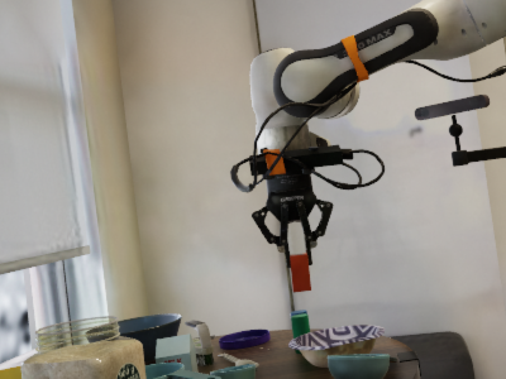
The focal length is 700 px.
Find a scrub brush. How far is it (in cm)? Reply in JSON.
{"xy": [201, 350], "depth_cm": 116.8}
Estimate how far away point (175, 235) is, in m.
2.79
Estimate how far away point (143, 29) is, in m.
2.84
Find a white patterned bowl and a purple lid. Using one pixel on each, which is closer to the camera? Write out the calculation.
White patterned bowl: at (358, 342), depth ≈ 103.7 cm
Purple lid: at (263, 334), depth ≈ 134.3 cm
Compare the depths: 103.7 < 134.3
Answer: white patterned bowl
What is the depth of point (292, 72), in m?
1.03
